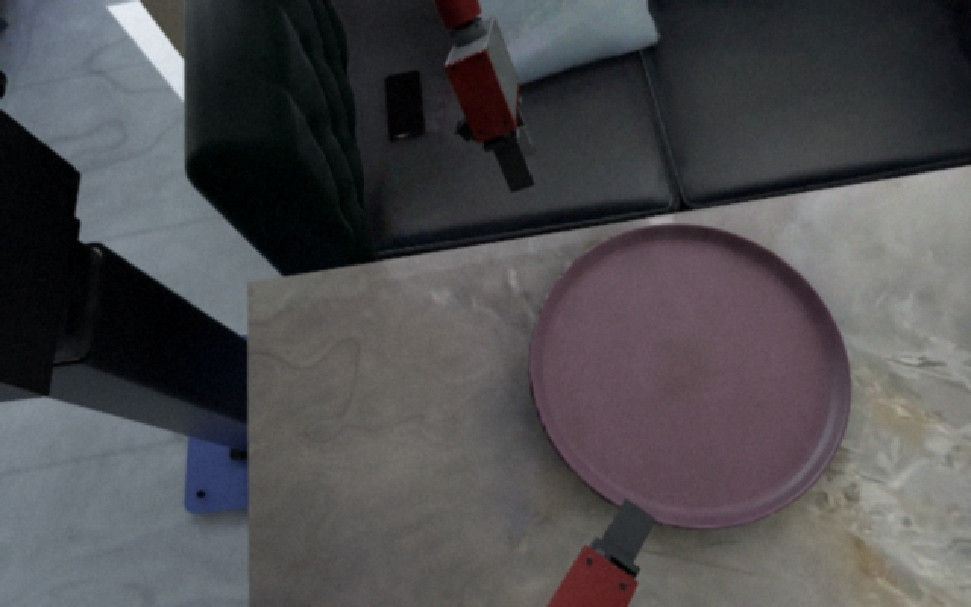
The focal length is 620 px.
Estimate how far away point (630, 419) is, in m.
0.70
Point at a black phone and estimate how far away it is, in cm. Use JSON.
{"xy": [398, 96], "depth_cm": 125.5}
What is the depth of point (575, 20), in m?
1.17
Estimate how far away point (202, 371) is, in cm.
101.5
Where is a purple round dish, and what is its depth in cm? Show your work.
Location: (691, 413)
Endpoints: (575, 261), (805, 491)
Size in the image = sqrt((805 - 575)^2 + (491 - 261)^2) = 325 px
Actual size ≈ 35.3 cm
Distance from the camera = focal length * actual size / size in the image = 620 * 35.3 / 325 = 67.3 cm
